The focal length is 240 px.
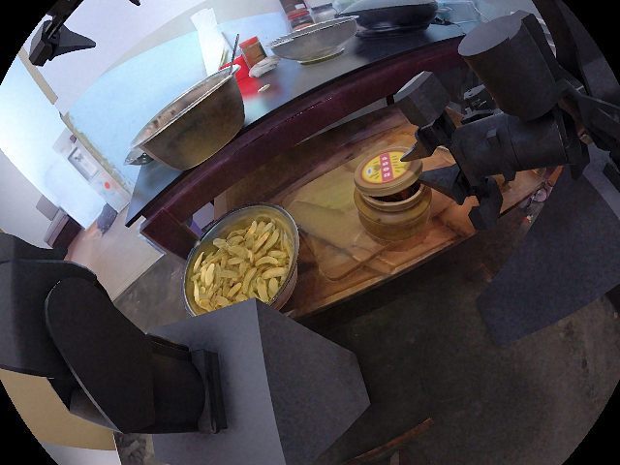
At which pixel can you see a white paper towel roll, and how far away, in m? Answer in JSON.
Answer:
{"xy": [211, 50], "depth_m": 0.525}

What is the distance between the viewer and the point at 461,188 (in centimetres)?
22.8

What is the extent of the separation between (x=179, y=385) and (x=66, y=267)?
0.095 meters

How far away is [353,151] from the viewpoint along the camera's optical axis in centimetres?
60.2

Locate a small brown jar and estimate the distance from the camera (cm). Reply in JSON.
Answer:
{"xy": [372, 215], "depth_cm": 33.7}

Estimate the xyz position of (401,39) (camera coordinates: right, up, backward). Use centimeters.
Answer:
(24.7, 52.1, -45.3)

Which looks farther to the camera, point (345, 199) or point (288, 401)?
point (345, 199)

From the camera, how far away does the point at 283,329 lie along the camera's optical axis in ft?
0.657

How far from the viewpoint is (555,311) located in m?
0.195

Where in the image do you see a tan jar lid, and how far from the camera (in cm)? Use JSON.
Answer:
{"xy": [383, 166], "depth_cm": 32.2}

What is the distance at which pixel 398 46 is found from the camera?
16.20 inches

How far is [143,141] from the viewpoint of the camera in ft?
0.850

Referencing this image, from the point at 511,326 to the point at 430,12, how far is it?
793 mm

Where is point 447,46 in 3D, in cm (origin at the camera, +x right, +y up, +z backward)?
(37.0, 50.0, -42.1)

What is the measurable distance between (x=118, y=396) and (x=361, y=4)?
2.778ft

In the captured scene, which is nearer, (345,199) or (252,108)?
(252,108)

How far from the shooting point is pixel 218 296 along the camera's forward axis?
0.381 metres

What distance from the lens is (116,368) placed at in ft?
0.223

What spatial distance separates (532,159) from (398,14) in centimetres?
56.0

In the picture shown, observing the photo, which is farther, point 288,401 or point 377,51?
point 377,51
